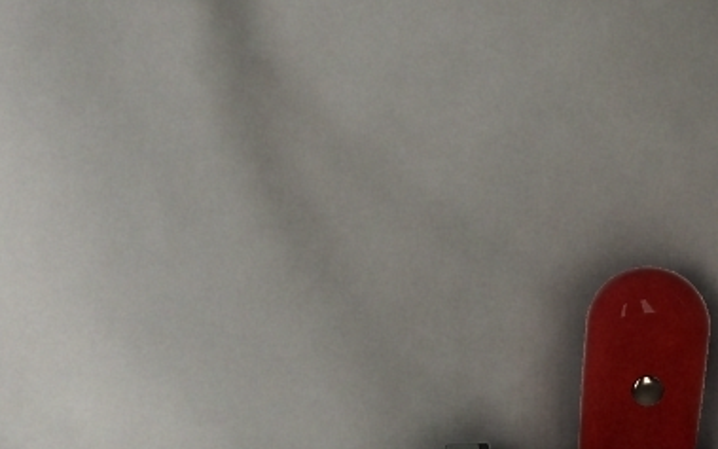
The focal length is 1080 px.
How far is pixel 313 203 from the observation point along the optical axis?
0.517 feet

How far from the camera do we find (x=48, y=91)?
0.157 metres

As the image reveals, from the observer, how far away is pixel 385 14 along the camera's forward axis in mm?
152

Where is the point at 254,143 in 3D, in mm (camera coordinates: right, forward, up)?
(-15, 156, 12)

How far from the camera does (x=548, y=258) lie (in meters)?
0.157

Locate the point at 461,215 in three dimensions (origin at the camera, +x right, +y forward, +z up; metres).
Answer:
(0.015, 0.157, 0.001)

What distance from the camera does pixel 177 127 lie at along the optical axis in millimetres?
157

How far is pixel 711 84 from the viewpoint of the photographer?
15.1cm

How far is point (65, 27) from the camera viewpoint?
15.5cm

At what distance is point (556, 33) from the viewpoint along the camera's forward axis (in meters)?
0.151

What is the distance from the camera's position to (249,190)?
0.158 m
